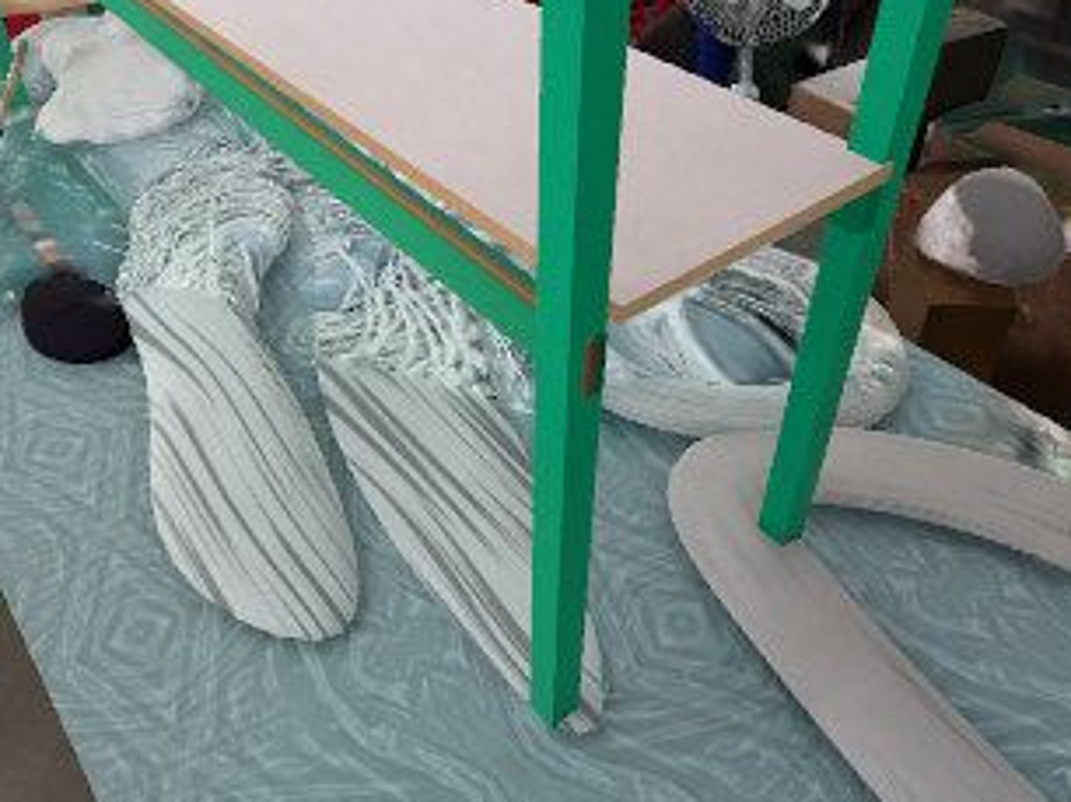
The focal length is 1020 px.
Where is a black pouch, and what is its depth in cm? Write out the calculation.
Position in the image: (61, 306)
Edges: (21, 320), (129, 320)
Apparent span = 129 - 21 = 108 px
True span ≈ 18.0 cm
Depth = focal length × true span / apparent span = 1020 × 18.0 / 108 = 170.0 cm
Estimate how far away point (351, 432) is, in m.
1.40
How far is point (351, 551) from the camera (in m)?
1.24
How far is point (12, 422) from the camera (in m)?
1.49
